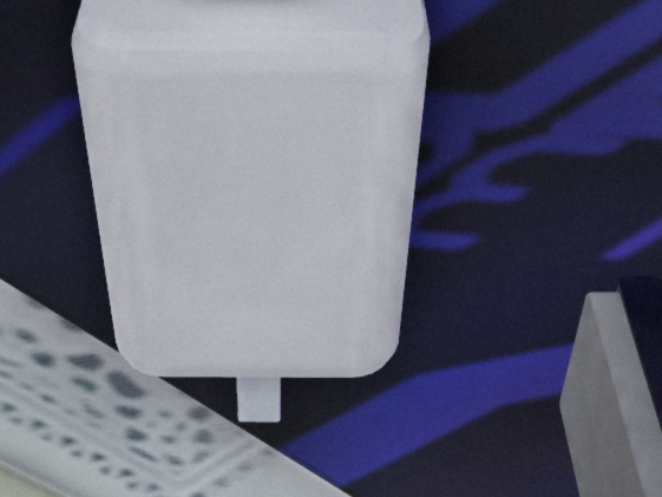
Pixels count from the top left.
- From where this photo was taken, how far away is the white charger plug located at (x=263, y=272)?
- about 138 mm
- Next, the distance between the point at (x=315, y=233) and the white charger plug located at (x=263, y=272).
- about 9 mm
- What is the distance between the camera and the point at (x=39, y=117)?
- about 155 mm
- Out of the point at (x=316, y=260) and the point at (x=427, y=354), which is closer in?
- the point at (x=316, y=260)
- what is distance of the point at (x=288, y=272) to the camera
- about 138 mm
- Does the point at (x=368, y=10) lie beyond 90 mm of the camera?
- yes
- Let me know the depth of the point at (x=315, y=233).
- about 134 mm
